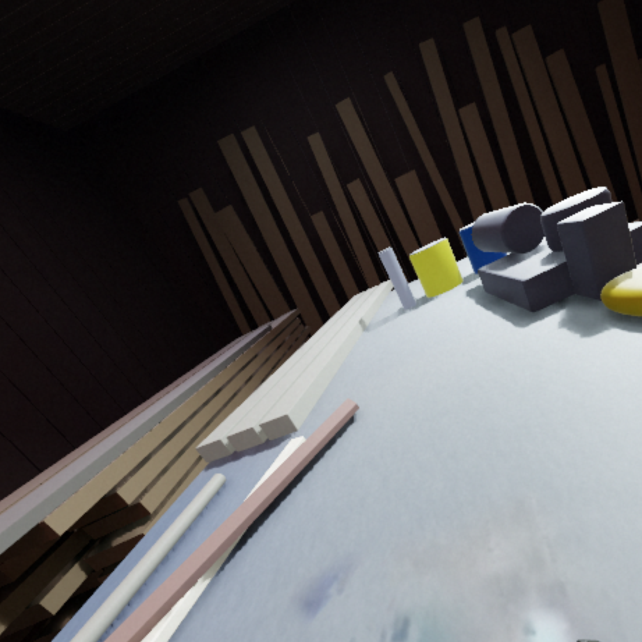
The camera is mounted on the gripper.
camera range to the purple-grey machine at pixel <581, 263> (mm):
363
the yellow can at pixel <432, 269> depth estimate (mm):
803
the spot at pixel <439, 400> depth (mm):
344
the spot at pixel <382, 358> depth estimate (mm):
584
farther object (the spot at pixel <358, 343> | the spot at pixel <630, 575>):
spot at pixel <358, 343>
